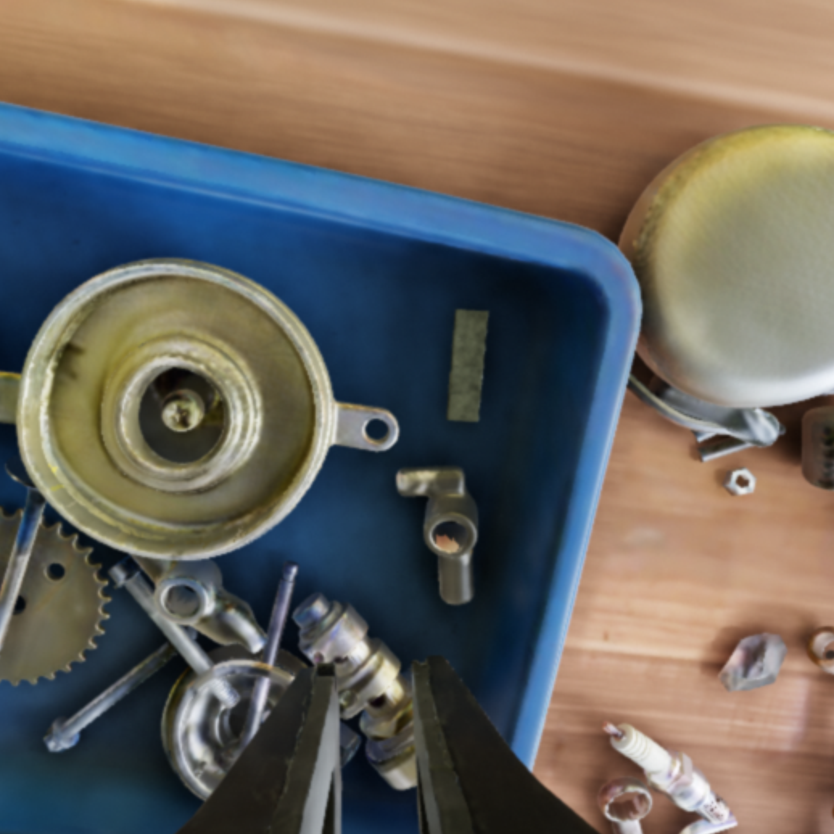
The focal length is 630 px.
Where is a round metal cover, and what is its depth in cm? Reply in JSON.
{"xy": [759, 319], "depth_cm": 14.6}
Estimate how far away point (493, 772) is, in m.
0.061
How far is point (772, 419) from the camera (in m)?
0.174
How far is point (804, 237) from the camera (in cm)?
14.2
